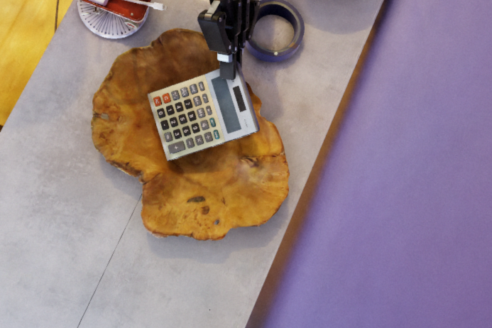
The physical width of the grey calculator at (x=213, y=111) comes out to 10.1 cm.
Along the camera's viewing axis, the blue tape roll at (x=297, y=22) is 67.9 cm out.
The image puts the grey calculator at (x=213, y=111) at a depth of 60.2 cm.
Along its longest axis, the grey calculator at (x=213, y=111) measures 14.1 cm.
